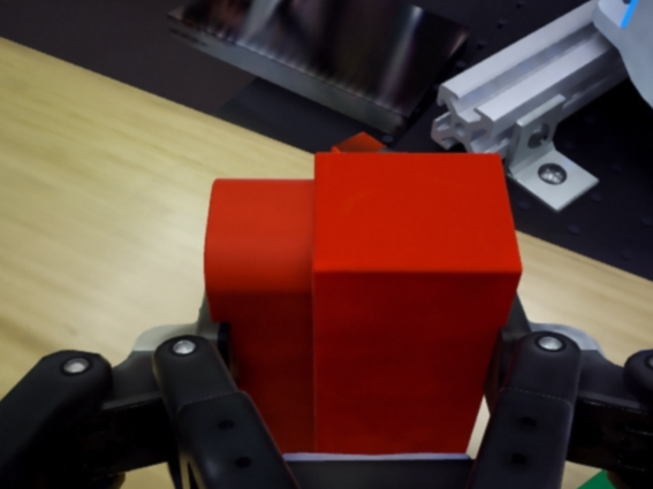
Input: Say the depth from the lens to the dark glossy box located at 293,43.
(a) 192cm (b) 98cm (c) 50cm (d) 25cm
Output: c
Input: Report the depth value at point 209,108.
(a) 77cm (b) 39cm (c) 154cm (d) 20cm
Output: c
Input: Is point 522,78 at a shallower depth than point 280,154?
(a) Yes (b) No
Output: b
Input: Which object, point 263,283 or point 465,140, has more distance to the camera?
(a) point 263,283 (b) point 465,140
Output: b
